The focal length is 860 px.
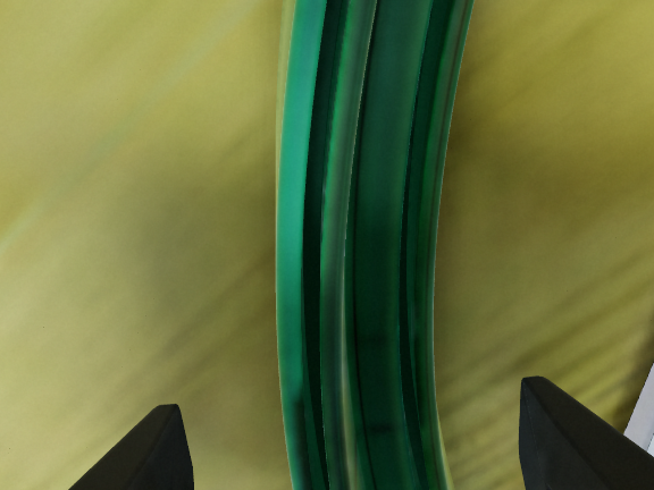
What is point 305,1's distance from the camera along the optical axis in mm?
87

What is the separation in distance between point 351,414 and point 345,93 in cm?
6.4

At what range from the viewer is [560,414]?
0.098m

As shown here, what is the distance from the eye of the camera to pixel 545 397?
10.4cm

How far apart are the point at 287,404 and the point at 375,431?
0.118 feet

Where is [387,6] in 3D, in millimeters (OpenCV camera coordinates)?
(8, -31, 110)

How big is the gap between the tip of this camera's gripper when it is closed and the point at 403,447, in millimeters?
33

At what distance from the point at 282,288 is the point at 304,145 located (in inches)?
0.76

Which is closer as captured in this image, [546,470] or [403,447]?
[546,470]

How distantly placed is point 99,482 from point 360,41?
54mm

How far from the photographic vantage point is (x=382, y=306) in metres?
0.133

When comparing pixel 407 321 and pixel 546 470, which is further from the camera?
pixel 407 321

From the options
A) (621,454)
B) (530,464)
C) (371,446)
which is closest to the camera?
(621,454)

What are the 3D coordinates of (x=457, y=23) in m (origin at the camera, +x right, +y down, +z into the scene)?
(0.017, -0.029, 0.111)

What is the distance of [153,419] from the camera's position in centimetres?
10.8

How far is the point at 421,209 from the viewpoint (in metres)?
0.124

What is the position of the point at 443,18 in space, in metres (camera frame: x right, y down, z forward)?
(0.016, -0.030, 0.114)

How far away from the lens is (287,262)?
0.103m

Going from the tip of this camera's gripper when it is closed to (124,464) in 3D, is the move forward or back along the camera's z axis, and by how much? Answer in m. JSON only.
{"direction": "back", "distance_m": 0.024}

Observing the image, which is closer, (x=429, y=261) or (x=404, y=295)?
(x=429, y=261)

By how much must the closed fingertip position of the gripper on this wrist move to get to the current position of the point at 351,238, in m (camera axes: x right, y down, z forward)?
(0.000, -0.026, 0.009)

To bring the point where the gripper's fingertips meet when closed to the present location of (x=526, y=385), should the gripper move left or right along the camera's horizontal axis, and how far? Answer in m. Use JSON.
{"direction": "right", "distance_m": 0.022}

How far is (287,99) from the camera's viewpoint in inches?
3.67

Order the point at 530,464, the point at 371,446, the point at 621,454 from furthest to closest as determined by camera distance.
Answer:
the point at 371,446 → the point at 530,464 → the point at 621,454

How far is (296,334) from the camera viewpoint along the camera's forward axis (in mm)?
108

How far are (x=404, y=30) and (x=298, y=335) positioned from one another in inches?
1.64
